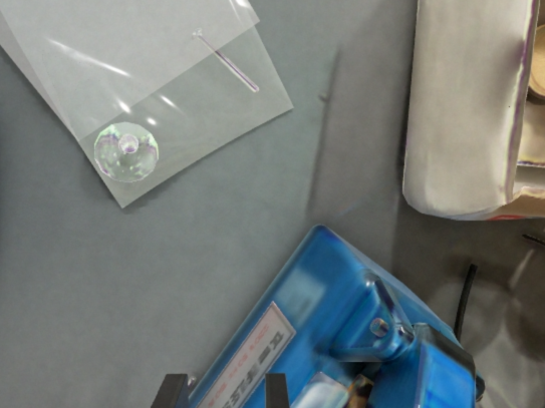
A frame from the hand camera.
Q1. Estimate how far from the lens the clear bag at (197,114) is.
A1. Around 24.5 cm.

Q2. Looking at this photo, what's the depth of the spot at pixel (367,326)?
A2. Around 19.2 cm.

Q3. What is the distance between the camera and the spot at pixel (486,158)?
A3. Around 20.7 cm.

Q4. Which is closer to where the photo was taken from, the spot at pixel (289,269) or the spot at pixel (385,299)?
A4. The spot at pixel (385,299).

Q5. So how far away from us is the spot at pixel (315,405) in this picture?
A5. Around 20.6 cm.

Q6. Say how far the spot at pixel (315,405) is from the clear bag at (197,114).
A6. Around 14.9 cm.

